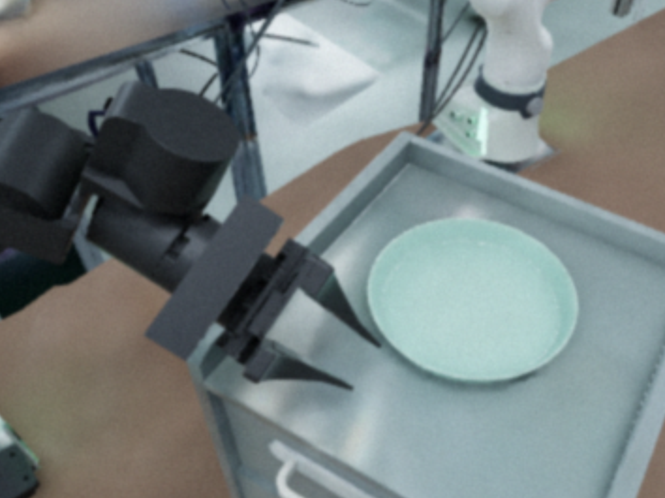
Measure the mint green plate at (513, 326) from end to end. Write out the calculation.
True size ≈ 18.4 cm
Edges: (368, 300), (576, 300)
Apparent size = 576 − 368 = 208 px
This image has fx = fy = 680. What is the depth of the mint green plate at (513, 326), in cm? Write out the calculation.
Depth = focal length × true size / apparent size = 680 × 18.4 / 208 = 60.2 cm
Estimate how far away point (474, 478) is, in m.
0.51
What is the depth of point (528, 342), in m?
0.59
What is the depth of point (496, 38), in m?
1.12
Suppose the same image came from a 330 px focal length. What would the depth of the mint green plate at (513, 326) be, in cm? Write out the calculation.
Depth = focal length × true size / apparent size = 330 × 18.4 / 208 = 29.2 cm
